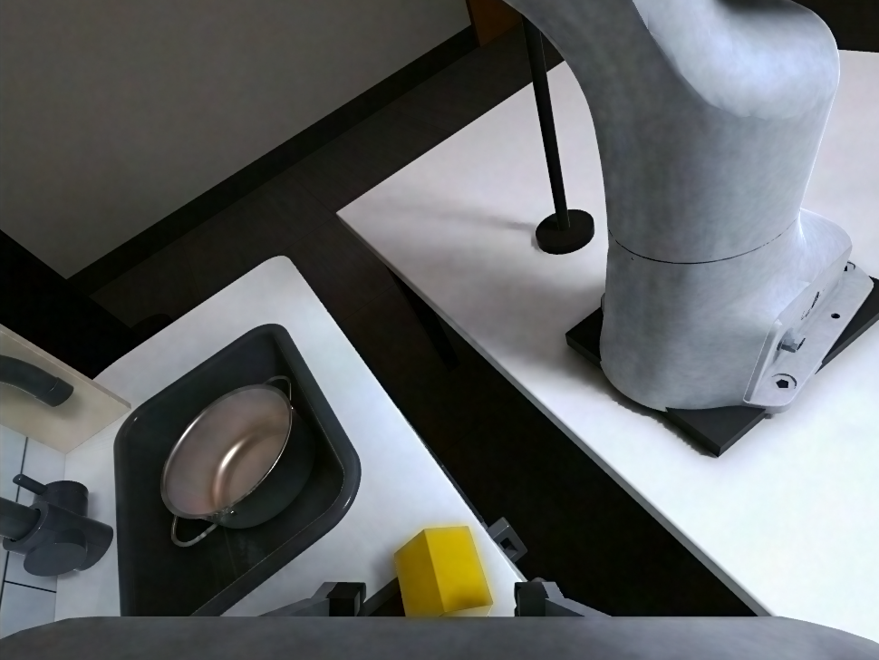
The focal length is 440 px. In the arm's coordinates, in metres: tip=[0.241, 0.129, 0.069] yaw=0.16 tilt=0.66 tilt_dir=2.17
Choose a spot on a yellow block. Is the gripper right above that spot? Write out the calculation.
Yellow block: at (455, 570)
Going straight down, the gripper lands at: (490, 629)
Error right in the picture ≈ -0.007 m
Error up in the picture ≈ 0.020 m
Picture right, in the arm's axes = (cos(yaw), sin(yaw)) = (cos(0.16), sin(0.16)) = (0.987, 0.159)
Picture up, in the arm's axes = (-sin(yaw), cos(yaw)) = (-0.159, 0.987)
Move = error right * picture right + error up * picture up = -0.007 * (0.987, 0.159) + 0.020 * (-0.159, 0.987) = (-0.010, 0.019) m
New position = tip + move = (0.241, 0.129) + (-0.010, 0.019) = (0.231, 0.148) m
Distance to move = sqrt((-0.010)^2 + 0.019^2) = 0.021 m
Lined up (within 0.02 m)? 0.021 >= 0.02, so no
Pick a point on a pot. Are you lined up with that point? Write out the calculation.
Pot: at (212, 463)
Going straight down, the gripper lands at: (490, 629)
Error right in the picture ≈ -0.271 m
Error up in the picture ≈ 0.153 m
Picture right, in the arm's axes = (cos(yaw), sin(yaw)) = (cos(0.16), sin(0.16)) = (0.987, 0.159)
Picture up, in the arm's axes = (-sin(yaw), cos(yaw)) = (-0.159, 0.987)
Move = error right * picture right + error up * picture up = -0.271 * (0.987, 0.159) + 0.153 * (-0.159, 0.987) = (-0.292, 0.108) m
New position = tip + move = (0.241, 0.129) + (-0.292, 0.108) = (-0.051, 0.237) m
Distance to move = sqrt((-0.292)^2 + 0.108^2) = 0.311 m
Lined up (within 0.02 m)? 0.311 >= 0.02, so no
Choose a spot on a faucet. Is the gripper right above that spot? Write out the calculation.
Faucet: at (57, 391)
Going straight down, the gripper lands at: (490, 629)
Error right in the picture ≈ -0.323 m
Error up in the picture ≈ 0.170 m
Picture right, in the arm's axes = (cos(yaw), sin(yaw)) = (cos(0.16), sin(0.16)) = (0.987, 0.159)
Picture up, in the arm's axes = (-sin(yaw), cos(yaw)) = (-0.159, 0.987)
Move = error right * picture right + error up * picture up = -0.323 * (0.987, 0.159) + 0.170 * (-0.159, 0.987) = (-0.346, 0.116) m
New position = tip + move = (0.241, 0.129) + (-0.346, 0.116) = (-0.105, 0.245) m
Distance to move = sqrt((-0.346)^2 + 0.116^2) = 0.365 m
Lined up (within 0.02 m)? 0.365 >= 0.02, so no
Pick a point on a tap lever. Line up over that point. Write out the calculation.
Tap lever: at (62, 485)
Going straight down, the gripper lands at: (490, 629)
Error right in the picture ≈ -0.314 m
Error up in the picture ≈ 0.103 m
Picture right, in the arm's axes = (cos(yaw), sin(yaw)) = (cos(0.16), sin(0.16)) = (0.987, 0.159)
Picture up, in the arm's axes = (-sin(yaw), cos(yaw)) = (-0.159, 0.987)
Move = error right * picture right + error up * picture up = -0.314 * (0.987, 0.159) + 0.103 * (-0.159, 0.987) = (-0.326, 0.052) m
New position = tip + move = (0.241, 0.129) + (-0.326, 0.052) = (-0.085, 0.181) m
Distance to move = sqrt((-0.326)^2 + 0.052^2) = 0.330 m
Lined up before the move (within 0.02 m)? 0.330 >= 0.02, so no
